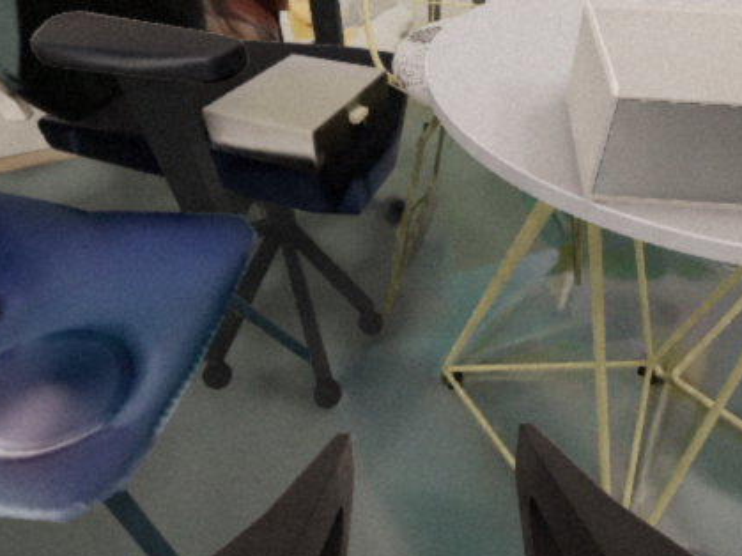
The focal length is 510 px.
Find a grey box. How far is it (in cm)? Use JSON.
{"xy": [300, 114], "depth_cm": 73.6}
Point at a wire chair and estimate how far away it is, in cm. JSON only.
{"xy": [397, 250], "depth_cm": 98.1}
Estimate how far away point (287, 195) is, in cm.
76.5
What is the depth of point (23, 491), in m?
0.431
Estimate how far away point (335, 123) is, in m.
0.748
